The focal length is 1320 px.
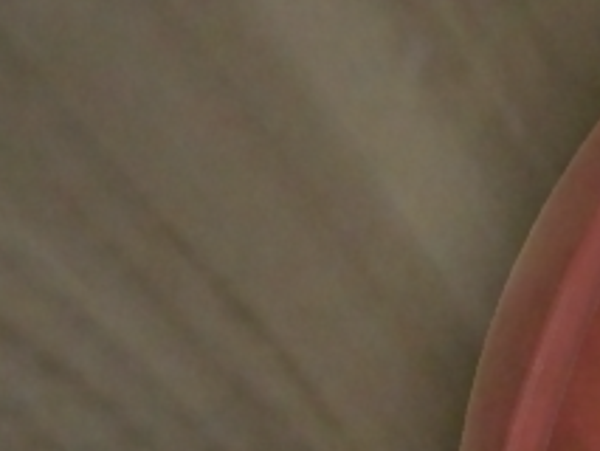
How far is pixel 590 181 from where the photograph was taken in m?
0.126

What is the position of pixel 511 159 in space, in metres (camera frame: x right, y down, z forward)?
(0.027, -0.009, 0.172)

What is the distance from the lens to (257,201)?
0.159m

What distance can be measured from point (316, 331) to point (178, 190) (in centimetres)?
2.5

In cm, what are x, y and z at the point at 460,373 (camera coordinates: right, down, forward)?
(2.1, 2.0, 17.4)

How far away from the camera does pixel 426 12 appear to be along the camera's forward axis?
16.3 cm

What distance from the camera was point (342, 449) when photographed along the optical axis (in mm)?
169

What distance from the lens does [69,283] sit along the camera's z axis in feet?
0.497

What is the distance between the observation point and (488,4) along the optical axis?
0.166 meters

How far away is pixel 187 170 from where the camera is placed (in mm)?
155

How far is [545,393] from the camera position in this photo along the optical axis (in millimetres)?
113

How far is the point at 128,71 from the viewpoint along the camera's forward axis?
0.150 metres

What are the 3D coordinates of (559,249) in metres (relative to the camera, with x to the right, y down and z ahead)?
(0.025, 0.002, 0.125)
